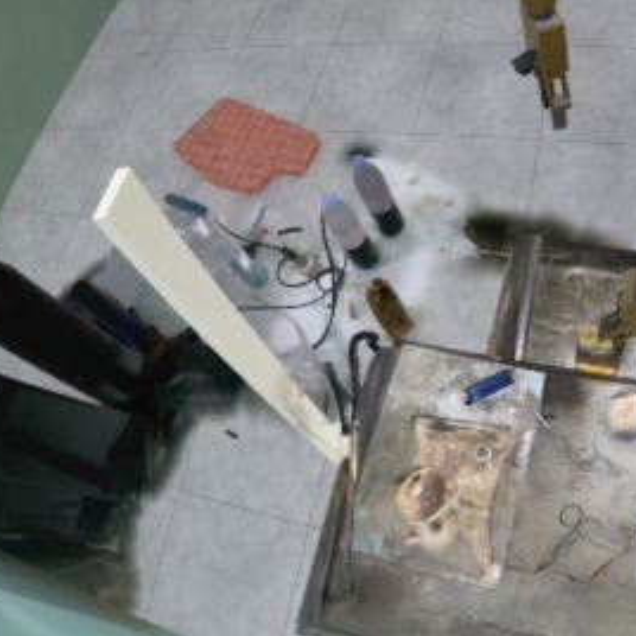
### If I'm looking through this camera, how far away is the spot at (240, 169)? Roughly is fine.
7ft

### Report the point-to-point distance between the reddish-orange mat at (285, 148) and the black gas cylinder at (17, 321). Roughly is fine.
3ft

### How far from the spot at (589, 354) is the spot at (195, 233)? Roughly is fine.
5ft

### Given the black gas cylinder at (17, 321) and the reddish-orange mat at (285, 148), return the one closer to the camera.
the black gas cylinder

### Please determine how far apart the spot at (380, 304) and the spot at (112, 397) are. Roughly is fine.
3ft

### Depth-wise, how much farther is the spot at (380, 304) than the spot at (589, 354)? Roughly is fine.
2ft

